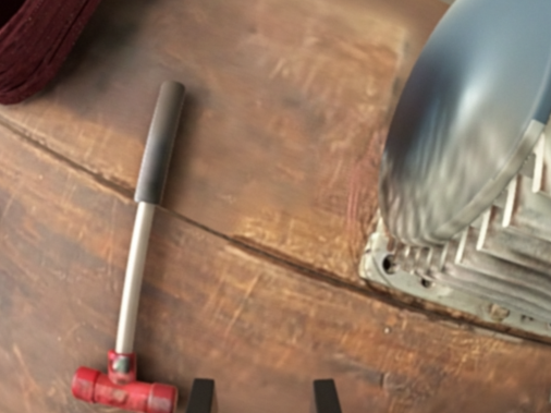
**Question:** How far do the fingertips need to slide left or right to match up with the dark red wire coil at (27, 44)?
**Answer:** Estimate: 213 mm to the left.

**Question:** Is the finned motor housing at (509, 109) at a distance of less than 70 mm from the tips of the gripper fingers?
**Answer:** no

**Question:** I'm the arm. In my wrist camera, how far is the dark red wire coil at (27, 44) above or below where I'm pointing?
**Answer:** 151 mm up.

